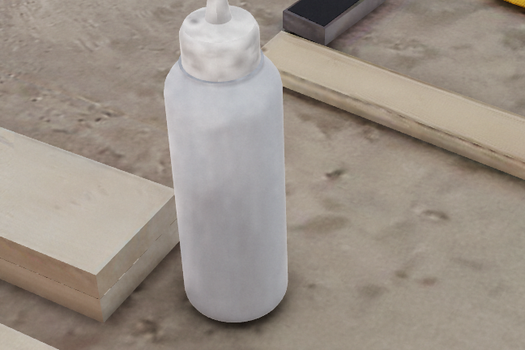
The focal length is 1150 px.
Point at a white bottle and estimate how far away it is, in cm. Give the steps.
Location: (247, 226)
Edges: (174, 191), (285, 182)
Size in the image = √((285 − 174)² + (191 − 182)²) = 111 px
Physical size ≈ 5.4 cm
Distance = focal length × physical size ÷ size in the image = 1150 × 5.4 ÷ 111 = 55.9 cm
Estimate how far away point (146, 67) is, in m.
0.790
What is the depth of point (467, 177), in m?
0.685
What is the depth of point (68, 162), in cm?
65.1
